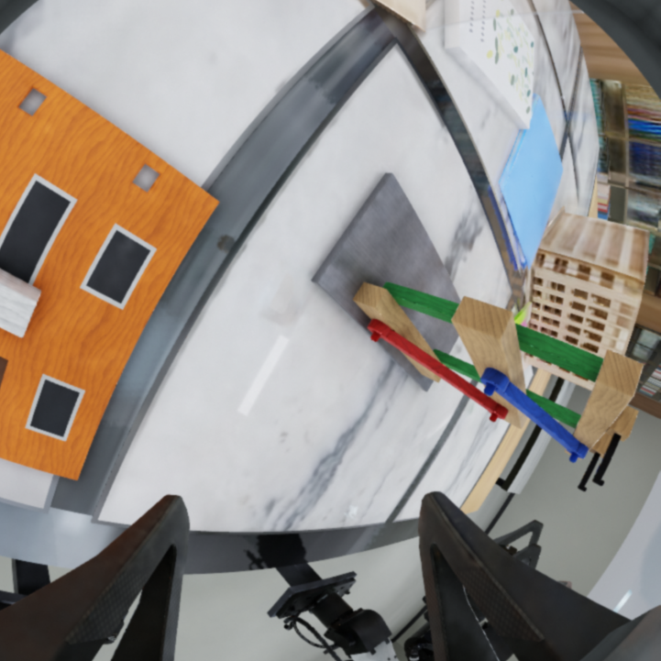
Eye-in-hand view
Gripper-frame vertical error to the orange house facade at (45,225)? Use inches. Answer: 3.2in up
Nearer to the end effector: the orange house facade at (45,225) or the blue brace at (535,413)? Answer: the orange house facade
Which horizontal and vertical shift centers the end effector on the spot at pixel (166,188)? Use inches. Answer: 3.3in to the left, 3.5in up
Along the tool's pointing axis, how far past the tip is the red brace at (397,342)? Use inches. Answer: about 8.7in
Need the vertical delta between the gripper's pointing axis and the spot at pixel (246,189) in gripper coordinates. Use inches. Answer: 3.3in up
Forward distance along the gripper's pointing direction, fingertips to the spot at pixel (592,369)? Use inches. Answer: about 3.1in
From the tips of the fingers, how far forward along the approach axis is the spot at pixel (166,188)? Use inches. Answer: about 5.7in
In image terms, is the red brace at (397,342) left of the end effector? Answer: no
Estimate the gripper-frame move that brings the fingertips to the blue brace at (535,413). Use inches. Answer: 7.3in to the right, 2.6in down, 4.6in forward
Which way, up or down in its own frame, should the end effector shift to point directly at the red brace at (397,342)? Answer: down
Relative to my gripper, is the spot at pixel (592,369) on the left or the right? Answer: right
